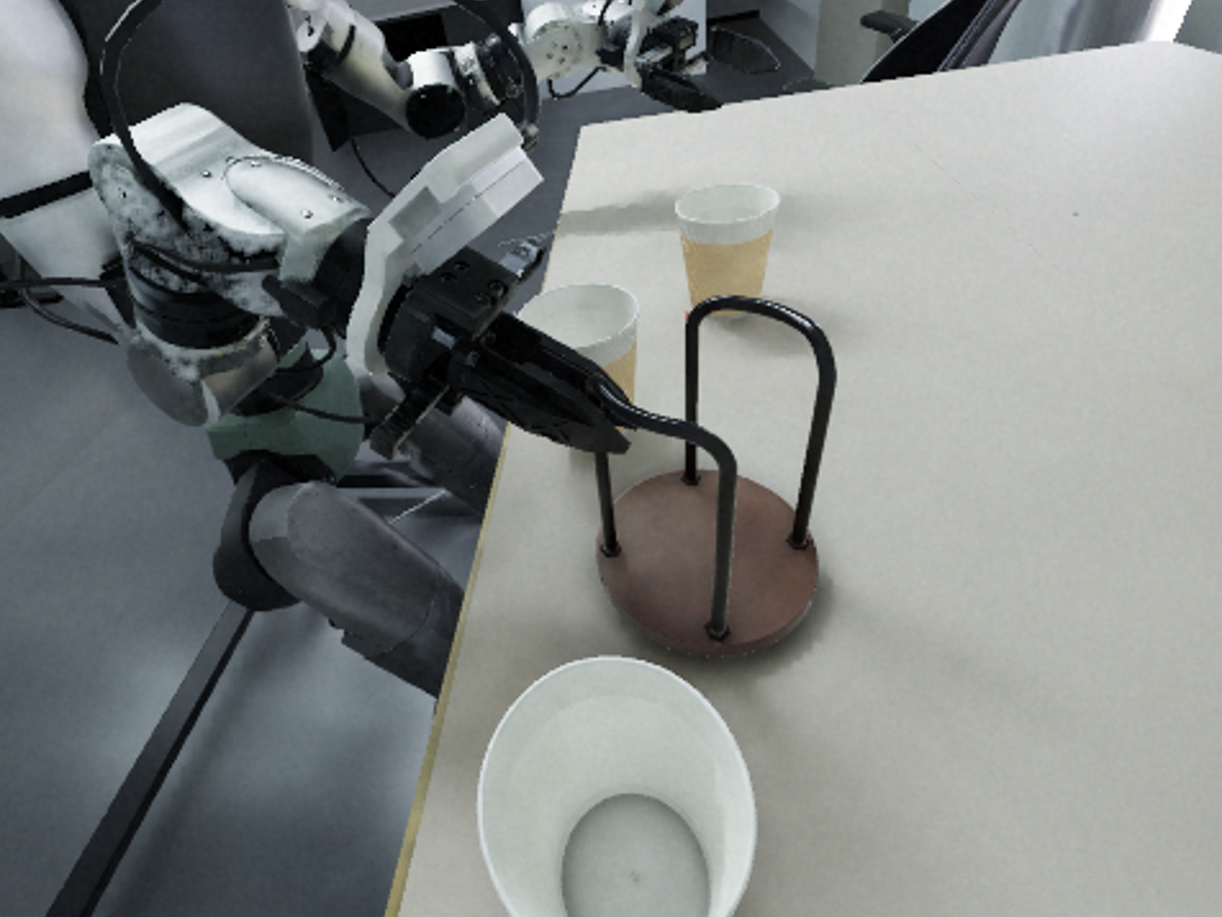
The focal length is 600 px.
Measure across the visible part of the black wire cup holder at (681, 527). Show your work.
Actual size ≈ 15.3 cm
Edge pixels: (711, 298), (711, 657)
Apparent size = 657 - 298 = 359 px
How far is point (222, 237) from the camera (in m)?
0.236
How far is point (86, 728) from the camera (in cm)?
114.9
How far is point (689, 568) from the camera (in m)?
0.288
